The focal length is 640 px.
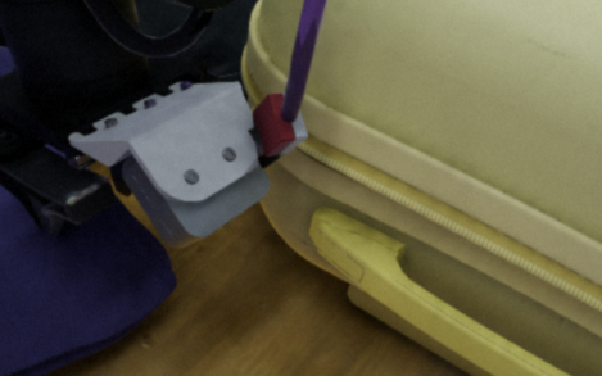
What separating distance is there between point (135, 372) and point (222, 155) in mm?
158

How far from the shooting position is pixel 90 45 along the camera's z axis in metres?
0.272

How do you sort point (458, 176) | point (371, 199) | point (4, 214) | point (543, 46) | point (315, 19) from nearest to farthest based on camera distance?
point (315, 19) < point (543, 46) < point (458, 176) < point (371, 199) < point (4, 214)

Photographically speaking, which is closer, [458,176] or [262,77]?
[458,176]

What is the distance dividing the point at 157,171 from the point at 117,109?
0.062 m

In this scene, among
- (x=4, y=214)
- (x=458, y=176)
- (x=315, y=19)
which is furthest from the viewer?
(x=4, y=214)

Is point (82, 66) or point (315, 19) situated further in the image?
point (82, 66)

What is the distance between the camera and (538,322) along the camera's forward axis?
0.995 ft

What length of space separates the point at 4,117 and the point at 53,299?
0.320 feet

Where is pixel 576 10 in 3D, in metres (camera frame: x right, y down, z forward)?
(0.101, -0.065, 0.227)

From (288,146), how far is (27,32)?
117 mm

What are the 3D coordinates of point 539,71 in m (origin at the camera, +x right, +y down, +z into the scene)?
(0.089, -0.043, 0.232)

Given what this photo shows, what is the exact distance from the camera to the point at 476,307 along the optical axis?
0.319 m

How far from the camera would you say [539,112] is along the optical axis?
0.238 meters

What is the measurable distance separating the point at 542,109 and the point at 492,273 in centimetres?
9.1

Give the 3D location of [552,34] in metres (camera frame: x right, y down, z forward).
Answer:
(0.092, -0.057, 0.229)

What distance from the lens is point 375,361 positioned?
14.57 inches

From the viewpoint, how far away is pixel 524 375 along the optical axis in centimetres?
28.7

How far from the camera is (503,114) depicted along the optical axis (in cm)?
24.6

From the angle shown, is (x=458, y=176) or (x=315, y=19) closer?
(x=315, y=19)

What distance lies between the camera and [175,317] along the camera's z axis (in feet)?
1.225

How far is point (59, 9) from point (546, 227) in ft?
0.707

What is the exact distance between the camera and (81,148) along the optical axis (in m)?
0.263
